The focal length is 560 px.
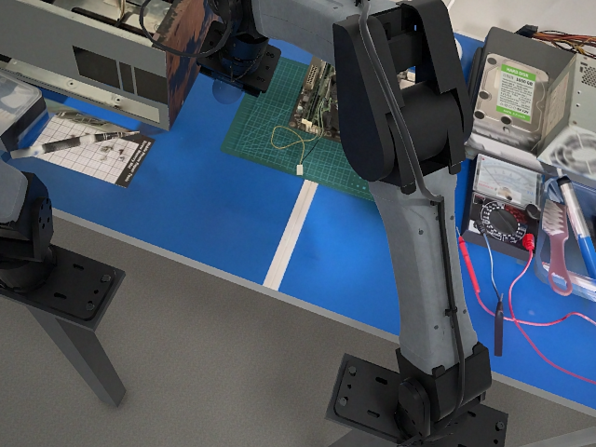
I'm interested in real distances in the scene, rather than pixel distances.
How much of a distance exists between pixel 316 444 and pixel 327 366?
190mm

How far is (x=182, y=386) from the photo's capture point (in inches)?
52.71

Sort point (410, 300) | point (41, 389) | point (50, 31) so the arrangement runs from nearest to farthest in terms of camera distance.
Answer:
point (410, 300) → point (50, 31) → point (41, 389)

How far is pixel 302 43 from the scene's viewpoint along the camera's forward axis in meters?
0.520

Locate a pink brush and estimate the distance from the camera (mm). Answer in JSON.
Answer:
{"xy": [558, 221], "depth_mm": 790}

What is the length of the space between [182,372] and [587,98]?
3.435ft

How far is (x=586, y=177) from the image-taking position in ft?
2.674

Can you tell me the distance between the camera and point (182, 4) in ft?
2.282

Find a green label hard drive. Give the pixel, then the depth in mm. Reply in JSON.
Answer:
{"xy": [518, 86], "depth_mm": 853}

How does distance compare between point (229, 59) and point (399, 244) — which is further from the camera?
point (229, 59)

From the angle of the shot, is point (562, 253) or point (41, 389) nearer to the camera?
point (562, 253)

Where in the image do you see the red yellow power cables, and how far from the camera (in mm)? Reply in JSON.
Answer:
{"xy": [578, 42], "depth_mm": 944}

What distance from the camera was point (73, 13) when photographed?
2.199 feet

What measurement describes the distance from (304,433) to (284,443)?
52 mm

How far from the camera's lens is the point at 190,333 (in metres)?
1.404

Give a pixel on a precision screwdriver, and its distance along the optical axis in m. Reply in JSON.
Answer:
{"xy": [26, 150], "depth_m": 0.748}

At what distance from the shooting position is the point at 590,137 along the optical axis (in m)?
0.753

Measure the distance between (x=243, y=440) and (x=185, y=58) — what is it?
2.984ft

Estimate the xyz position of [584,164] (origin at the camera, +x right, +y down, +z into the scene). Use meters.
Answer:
(0.410, -0.085, 0.796)

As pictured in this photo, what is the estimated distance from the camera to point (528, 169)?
2.767 feet

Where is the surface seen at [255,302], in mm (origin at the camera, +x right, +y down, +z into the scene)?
(-112, 208, 1469)

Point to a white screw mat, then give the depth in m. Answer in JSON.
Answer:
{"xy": [132, 151], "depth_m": 0.787}
